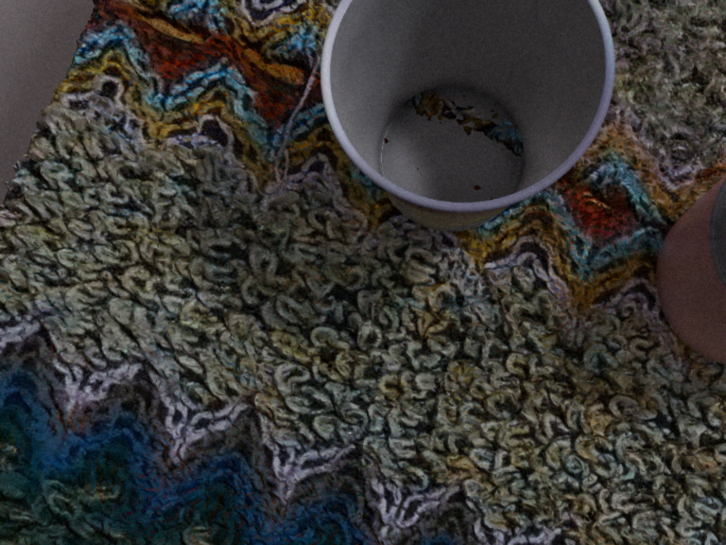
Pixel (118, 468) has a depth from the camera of 534 mm.
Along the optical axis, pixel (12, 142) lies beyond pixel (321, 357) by 730 mm.
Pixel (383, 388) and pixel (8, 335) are 143 mm apart.
